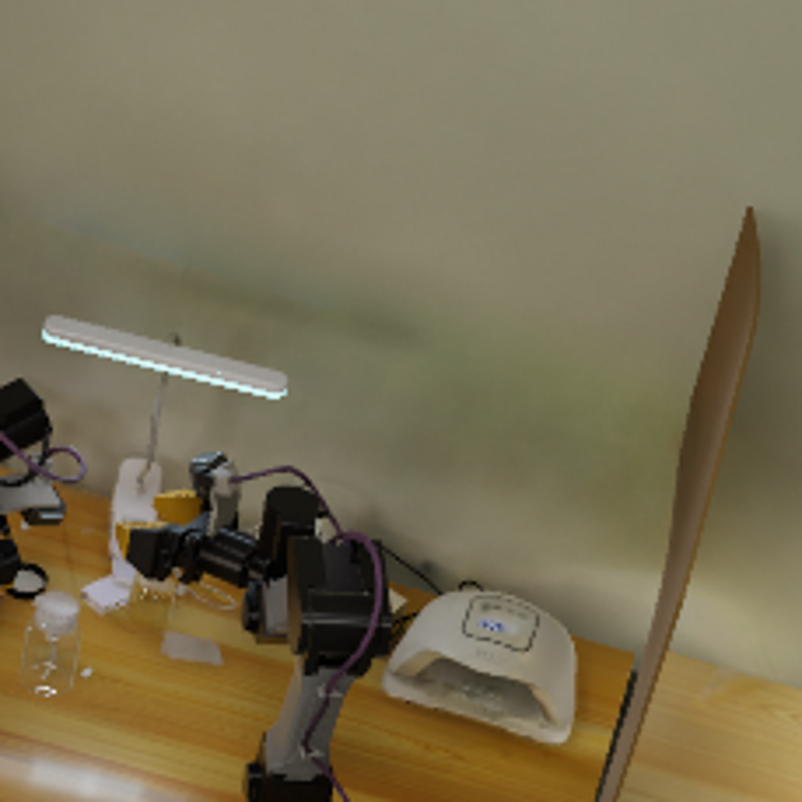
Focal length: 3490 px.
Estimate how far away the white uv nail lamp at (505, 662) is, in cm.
391.1
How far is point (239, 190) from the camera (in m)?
3.735
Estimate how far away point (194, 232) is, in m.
3.779
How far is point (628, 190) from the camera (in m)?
3.668
